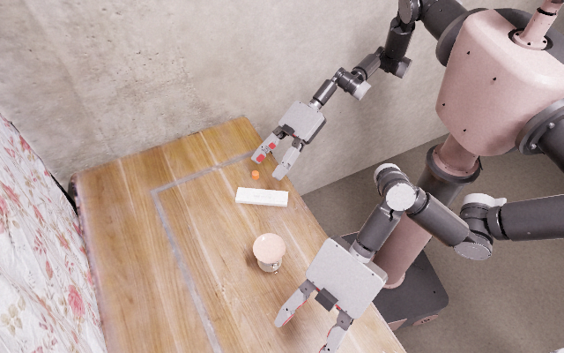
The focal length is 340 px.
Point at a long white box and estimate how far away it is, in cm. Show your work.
Position in the image: (243, 194)
Edge pixels: (236, 194), (287, 199)
Size in the image = √((287 - 236)² + (199 - 194)²) = 51 px
Real size ≈ 18.9 cm
Distance = focal length · real size / size in the image = 340 · 18.9 / 51 = 126.0 cm
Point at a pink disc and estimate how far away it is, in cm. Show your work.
Position in the image: (270, 251)
Edge pixels: (253, 247), (285, 247)
Size in the image = 285 - 253 = 32 px
Real size ≈ 9.9 cm
Distance = focal length · real size / size in the image = 340 · 9.9 / 32 = 105.2 cm
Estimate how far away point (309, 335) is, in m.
0.990
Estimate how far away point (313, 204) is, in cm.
230.4
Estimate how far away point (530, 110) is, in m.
0.722
